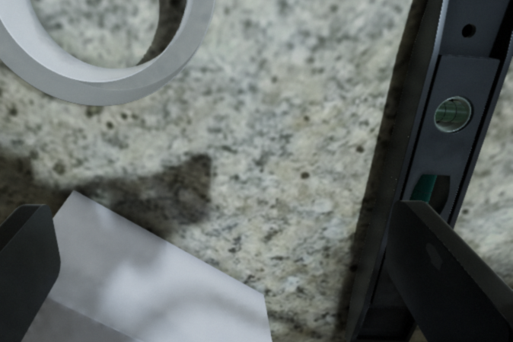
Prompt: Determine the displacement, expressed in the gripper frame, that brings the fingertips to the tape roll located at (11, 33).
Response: 85 mm to the left, 45 mm up, 56 mm forward

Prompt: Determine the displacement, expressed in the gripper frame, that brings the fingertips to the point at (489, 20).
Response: 124 mm to the right, 48 mm up, 81 mm forward

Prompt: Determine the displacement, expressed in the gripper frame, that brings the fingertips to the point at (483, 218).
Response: 158 mm to the right, 67 mm down, 92 mm forward

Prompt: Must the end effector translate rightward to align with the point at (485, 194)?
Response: yep

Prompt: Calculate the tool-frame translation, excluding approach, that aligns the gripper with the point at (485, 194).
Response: 155 mm to the right, 50 mm down

